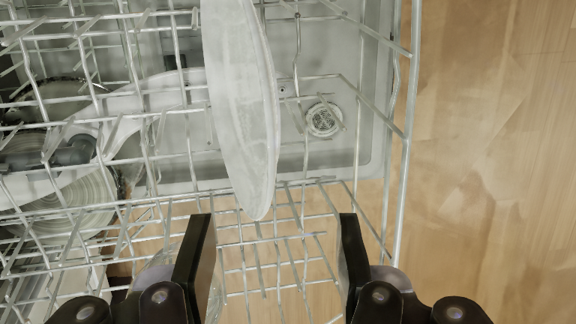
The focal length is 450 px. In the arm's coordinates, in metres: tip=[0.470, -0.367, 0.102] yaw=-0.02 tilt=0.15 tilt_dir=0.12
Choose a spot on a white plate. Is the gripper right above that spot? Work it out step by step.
White plate: pixel (239, 95)
Going straight down, the gripper lands at: (243, 81)
Error right in the image ~ -0.003 m
Error up in the image ~ -0.017 m
Image right, in the arm's axes = (cos(yaw), sin(yaw)) = (cos(-0.02), sin(-0.02)) = (1.000, -0.020)
Image up, in the arm's axes = (-sin(yaw), cos(yaw)) = (0.020, 1.000)
Move = error right * image right + error up * image up = -0.003 * (1.000, -0.020) + (-0.017) * (0.020, 1.000) = (-0.003, -0.017) m
Goal = tip + move = (0.470, -0.367) + (-0.003, -0.017) = (0.467, -0.384) m
Length of the move = sqrt((-0.003)**2 + (-0.017)**2) = 0.017 m
Lined up (within 0.02 m)? 0.017 < 0.02, so yes
